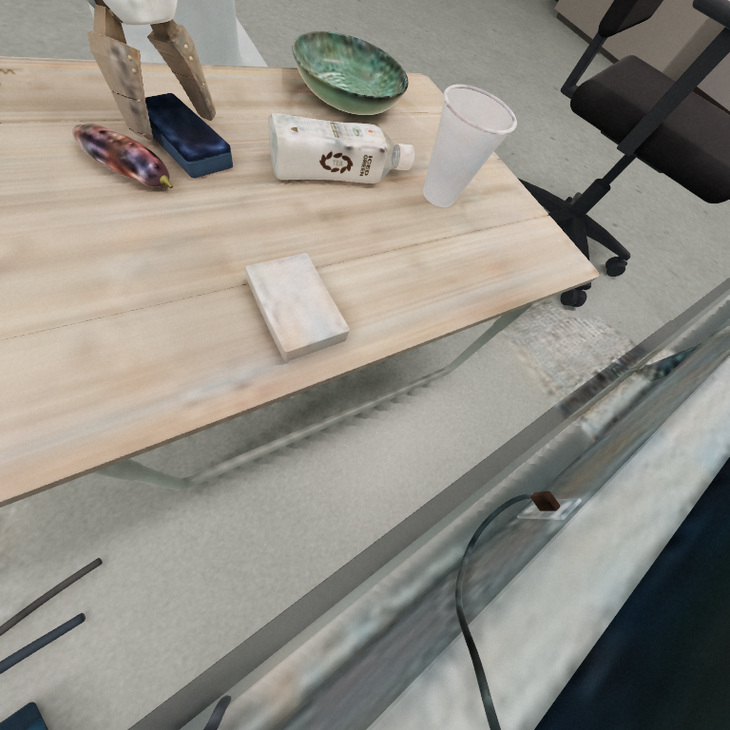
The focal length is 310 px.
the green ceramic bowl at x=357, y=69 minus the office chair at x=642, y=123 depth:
-0.146 metres
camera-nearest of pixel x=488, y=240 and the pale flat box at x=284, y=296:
The pale flat box at x=284, y=296
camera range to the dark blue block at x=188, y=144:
0.387 metres
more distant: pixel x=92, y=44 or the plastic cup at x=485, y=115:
The plastic cup at x=485, y=115
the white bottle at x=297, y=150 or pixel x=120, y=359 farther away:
The white bottle at x=297, y=150
